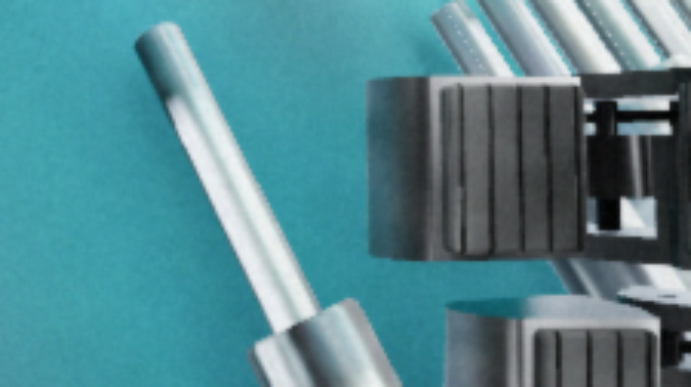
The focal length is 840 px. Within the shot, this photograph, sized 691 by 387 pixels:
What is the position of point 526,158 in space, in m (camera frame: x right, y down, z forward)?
(0.021, -0.005, 0.108)

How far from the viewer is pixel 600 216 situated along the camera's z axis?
0.411 feet

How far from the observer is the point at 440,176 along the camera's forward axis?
0.354ft

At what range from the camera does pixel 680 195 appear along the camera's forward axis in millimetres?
113

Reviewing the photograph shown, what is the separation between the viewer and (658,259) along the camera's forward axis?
4.62 inches

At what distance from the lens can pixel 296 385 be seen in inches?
3.99

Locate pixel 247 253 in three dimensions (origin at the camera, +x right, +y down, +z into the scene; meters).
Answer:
(-0.013, 0.007, 0.107)

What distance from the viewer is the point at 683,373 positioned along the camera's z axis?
0.394 ft

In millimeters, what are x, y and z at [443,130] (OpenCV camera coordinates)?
(11, -8, 107)

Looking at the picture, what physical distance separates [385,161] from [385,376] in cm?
2.6

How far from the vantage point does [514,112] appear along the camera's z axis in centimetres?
10.8

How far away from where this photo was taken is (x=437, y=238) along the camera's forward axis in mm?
108

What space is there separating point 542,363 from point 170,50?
0.059 m

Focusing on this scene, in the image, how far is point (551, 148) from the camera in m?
0.109
